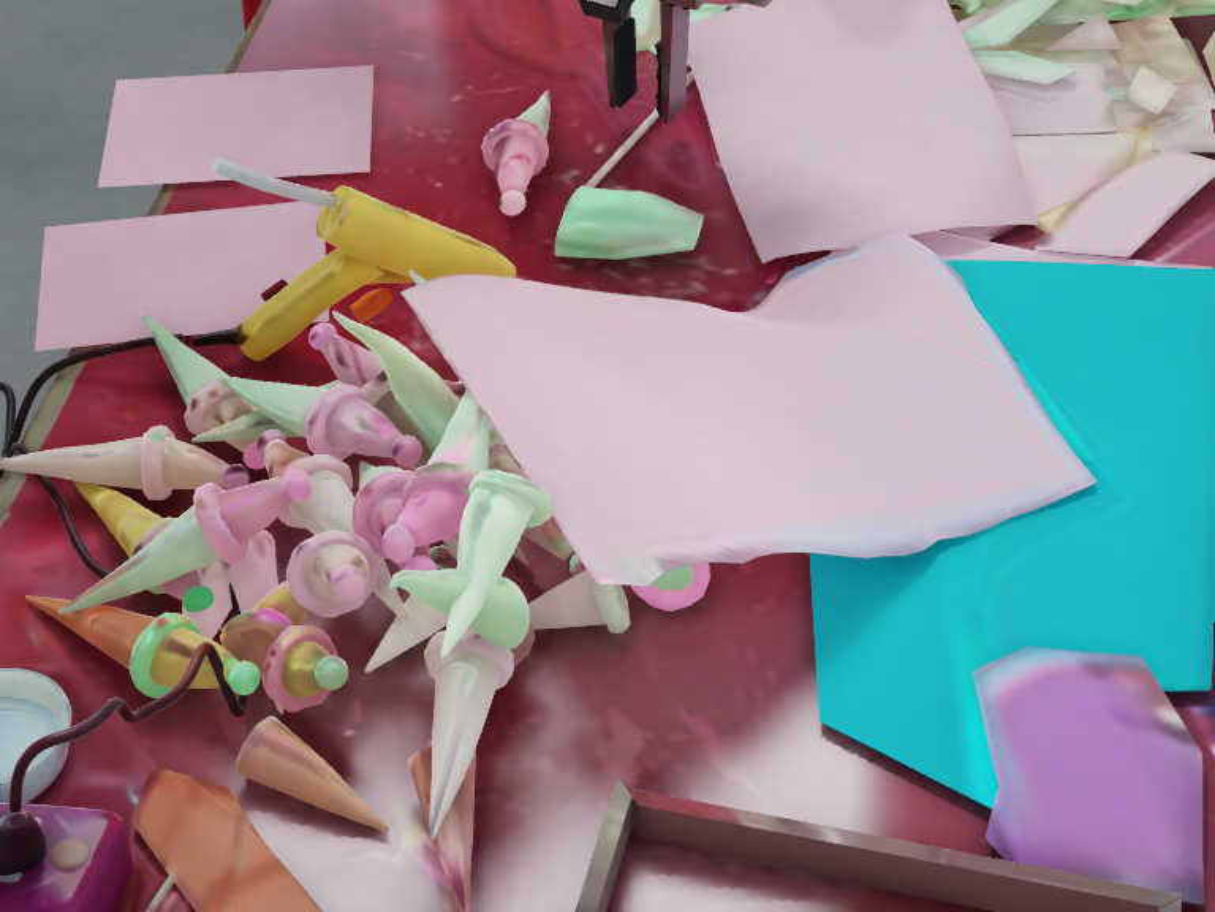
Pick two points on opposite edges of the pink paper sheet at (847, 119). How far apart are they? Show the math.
Real size ≈ 15.3 cm
Edges: (713, 139), (994, 99)
Size in pixels = √((994 − 713)² + (139 − 99)²) = 284 px
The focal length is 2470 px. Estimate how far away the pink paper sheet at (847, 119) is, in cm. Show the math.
Distance = focal length × real size ÷ size in pixels = 2470 × 15.3 ÷ 284 = 133.1 cm
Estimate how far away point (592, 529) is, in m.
1.014
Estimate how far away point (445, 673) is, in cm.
99.5
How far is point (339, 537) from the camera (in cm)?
104.3
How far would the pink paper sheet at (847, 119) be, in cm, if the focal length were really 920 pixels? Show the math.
Distance = focal length × real size ÷ size in pixels = 920 × 15.3 ÷ 284 = 49.6 cm
